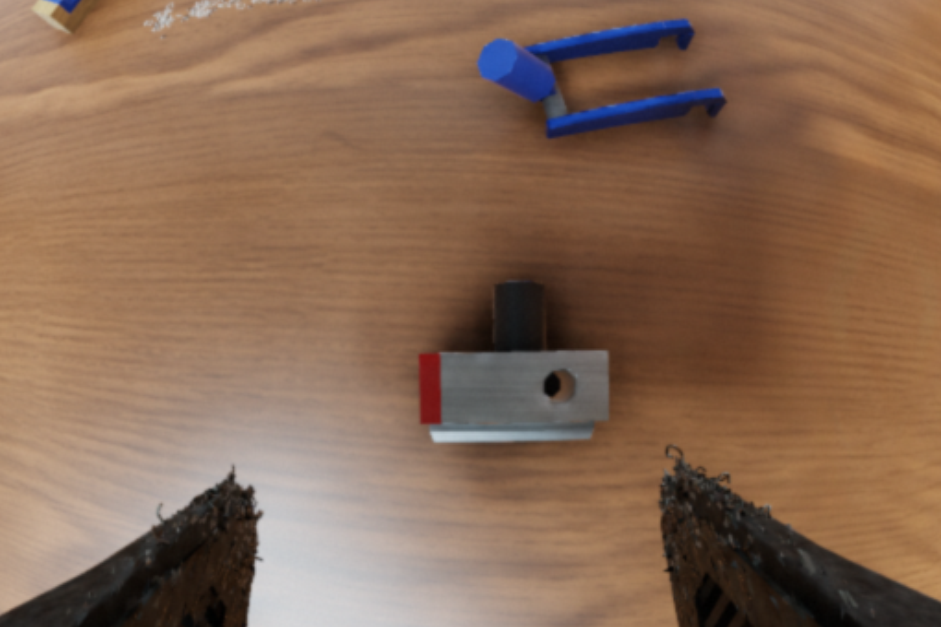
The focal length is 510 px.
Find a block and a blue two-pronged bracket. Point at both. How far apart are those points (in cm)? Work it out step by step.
Block: pixel (471, 395), depth ~ 12.9 cm
Blue two-pronged bracket: pixel (497, 63), depth ~ 12.7 cm
Gap in the image plane ~ 9.2 cm
Depth gap = 12.9 - 12.7 = 0.2 cm
Distance = sqrt(gap in the image plane**2 + depth gap**2) = sqrt(9.2**2 + 0.2**2) = 9.2 cm
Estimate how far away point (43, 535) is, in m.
0.162
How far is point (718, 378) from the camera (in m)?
0.149
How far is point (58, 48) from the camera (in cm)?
16.9
